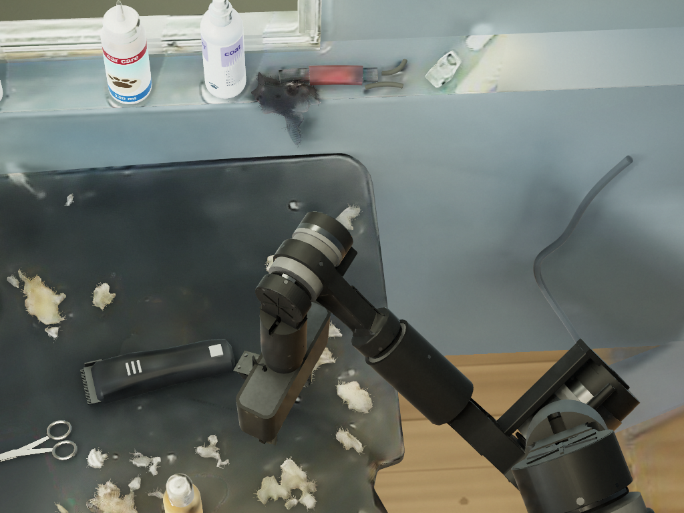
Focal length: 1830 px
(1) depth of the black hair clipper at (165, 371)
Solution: It's about 7ft away.
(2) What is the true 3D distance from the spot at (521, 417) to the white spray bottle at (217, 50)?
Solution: The distance is about 2ft.
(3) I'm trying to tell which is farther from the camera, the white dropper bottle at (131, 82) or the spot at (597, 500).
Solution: The white dropper bottle at (131, 82) sits farther back.
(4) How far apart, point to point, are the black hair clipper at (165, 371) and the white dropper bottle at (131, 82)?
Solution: It's about 1ft.
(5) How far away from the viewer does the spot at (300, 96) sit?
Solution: That's 7ft.
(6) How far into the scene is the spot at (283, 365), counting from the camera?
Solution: The spot at (283, 365) sits about 6ft away.
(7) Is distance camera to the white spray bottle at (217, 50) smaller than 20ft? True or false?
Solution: True
